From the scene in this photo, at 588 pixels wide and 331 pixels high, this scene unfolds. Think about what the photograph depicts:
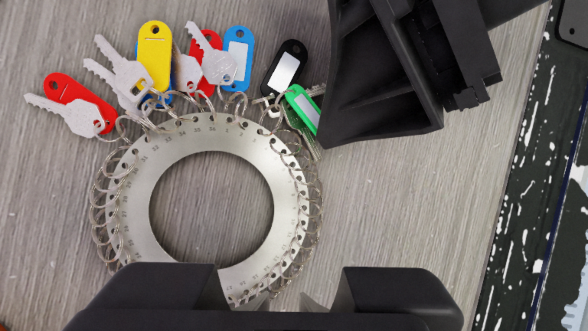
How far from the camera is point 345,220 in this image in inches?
7.91

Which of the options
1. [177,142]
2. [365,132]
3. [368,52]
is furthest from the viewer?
[177,142]

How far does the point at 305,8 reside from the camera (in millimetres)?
188

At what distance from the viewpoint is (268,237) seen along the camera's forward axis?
0.180 meters

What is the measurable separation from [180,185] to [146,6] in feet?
0.422

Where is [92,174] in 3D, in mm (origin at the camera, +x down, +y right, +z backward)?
(6, -142, -170)

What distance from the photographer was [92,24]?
0.166 metres

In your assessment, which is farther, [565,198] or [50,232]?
[565,198]

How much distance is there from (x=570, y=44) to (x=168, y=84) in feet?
1.153

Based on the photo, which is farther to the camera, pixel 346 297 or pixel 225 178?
pixel 225 178

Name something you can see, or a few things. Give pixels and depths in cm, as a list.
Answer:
- yellow plastic key tag [152, 57]: 16.2 cm
- grey round keyring disc [136, 241]: 16.6 cm
- red tag [217, 43]: 17.4 cm
- green plastic key tag [301, 106]: 17.1 cm

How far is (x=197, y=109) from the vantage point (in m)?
0.174

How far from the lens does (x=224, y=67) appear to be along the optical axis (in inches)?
6.74

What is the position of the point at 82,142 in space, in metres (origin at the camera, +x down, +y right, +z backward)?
(-0.016, -0.148, -0.168)

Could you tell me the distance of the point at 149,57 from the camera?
16.2cm

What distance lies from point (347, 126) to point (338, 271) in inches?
4.88

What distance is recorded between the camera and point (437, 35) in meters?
0.098

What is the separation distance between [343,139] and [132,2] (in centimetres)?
17.5
